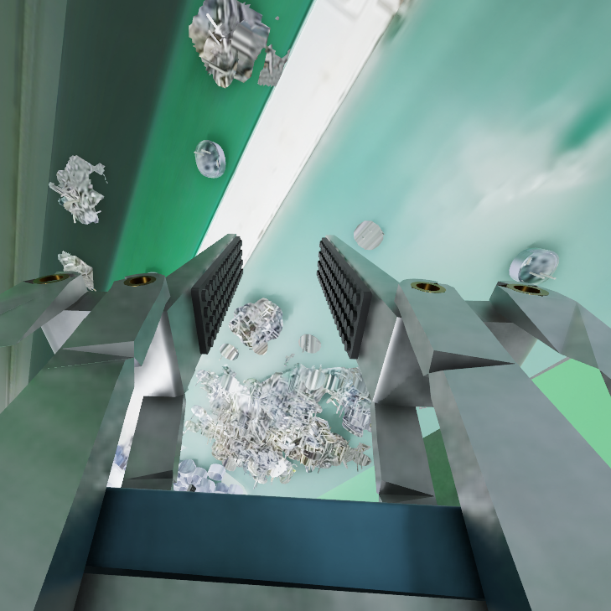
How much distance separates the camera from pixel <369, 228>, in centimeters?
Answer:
Close to 23.9 cm.
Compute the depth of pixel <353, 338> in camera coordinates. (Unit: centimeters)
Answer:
Around 7.0 cm.
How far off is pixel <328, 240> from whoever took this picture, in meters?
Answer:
I'd say 0.121 m.
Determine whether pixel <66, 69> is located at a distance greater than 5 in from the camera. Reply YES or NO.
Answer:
YES
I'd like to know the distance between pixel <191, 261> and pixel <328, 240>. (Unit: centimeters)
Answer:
Close to 6.5 cm.
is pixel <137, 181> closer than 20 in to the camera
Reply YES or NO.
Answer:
YES
